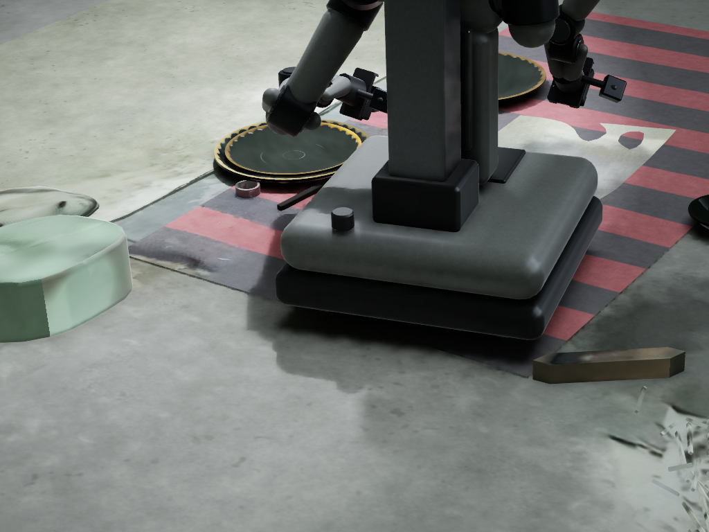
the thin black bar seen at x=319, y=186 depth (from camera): 11.3 feet
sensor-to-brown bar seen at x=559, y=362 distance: 8.9 feet
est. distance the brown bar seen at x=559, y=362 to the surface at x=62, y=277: 2.9 feet
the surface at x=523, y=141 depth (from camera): 11.9 feet
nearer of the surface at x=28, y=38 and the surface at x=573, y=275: the surface at x=573, y=275
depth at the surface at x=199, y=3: 15.1 feet
